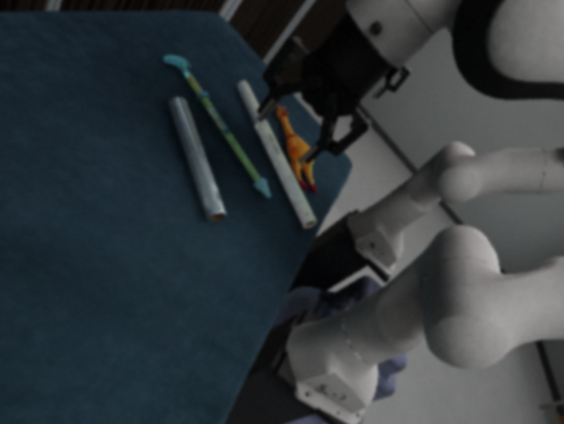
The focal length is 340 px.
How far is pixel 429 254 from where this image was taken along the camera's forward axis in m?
0.50

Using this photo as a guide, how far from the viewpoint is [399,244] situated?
3.241 feet

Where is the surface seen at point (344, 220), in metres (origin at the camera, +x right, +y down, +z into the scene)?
(0.206, 0.033, 1.073)

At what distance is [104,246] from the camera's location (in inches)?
21.97

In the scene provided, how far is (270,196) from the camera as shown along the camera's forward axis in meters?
0.89

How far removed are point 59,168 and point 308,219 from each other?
509 millimetres

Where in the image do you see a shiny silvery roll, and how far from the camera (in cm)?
[199,168], 74.0 cm

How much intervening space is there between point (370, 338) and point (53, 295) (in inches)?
17.44

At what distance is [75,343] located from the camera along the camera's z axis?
45.8cm

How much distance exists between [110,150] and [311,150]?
1.318 feet

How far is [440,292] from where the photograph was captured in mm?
405

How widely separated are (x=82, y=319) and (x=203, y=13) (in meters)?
1.07

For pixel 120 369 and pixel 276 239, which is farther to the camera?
pixel 276 239

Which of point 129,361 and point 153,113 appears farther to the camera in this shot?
point 153,113

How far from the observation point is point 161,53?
0.95 meters

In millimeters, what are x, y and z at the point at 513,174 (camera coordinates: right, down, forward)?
(556, -88, 764)

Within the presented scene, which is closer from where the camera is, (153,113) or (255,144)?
(153,113)

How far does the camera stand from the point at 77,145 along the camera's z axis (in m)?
0.64

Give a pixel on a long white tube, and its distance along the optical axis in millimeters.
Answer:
(303, 215), 888 millimeters
